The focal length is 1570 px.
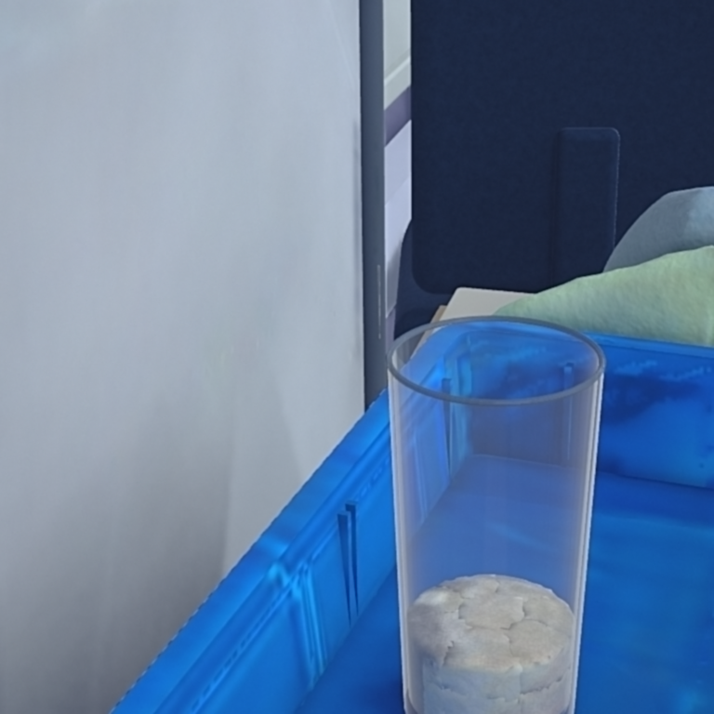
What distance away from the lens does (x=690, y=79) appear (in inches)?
58.21

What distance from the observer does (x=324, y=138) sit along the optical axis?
1.145m

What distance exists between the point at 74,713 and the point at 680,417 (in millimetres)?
300

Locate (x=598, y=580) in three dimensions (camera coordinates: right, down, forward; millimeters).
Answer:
(94, 87, 612)

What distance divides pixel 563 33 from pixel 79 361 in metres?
0.895

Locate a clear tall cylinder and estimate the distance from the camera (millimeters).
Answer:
(487, 586), 485 millimeters

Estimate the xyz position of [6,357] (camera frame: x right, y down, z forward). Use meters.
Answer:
(-0.136, 0.000, 0.610)

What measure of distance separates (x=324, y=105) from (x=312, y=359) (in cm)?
18.4

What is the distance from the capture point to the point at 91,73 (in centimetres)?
68.0

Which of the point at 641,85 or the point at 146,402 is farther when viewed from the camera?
the point at 641,85

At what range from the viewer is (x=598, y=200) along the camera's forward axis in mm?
1515

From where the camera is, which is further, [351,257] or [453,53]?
[453,53]

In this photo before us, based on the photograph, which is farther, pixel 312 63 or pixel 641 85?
pixel 641 85

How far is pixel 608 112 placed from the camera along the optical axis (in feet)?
4.906

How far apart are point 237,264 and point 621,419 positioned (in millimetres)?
320

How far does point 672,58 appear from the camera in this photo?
147.2 cm

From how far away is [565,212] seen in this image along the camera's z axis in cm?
152.1

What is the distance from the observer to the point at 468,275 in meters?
1.568
